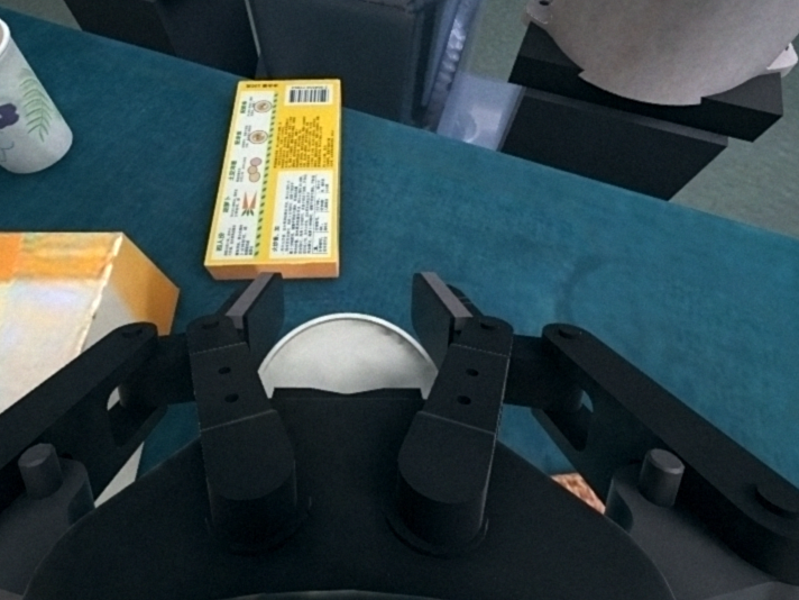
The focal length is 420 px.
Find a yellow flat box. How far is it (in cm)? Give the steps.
Position in the image: (300, 167)
Edge pixels: (221, 178), (339, 180)
Span in the image = sqrt((339 - 221)^2 + (180 - 178)^2) = 118 px
Real span ≈ 7.6 cm
Depth = focal length * real span / span in the image = 420 * 7.6 / 118 = 27.1 cm
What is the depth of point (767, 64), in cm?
28.1
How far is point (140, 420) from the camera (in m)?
0.10
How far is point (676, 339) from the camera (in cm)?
22.4
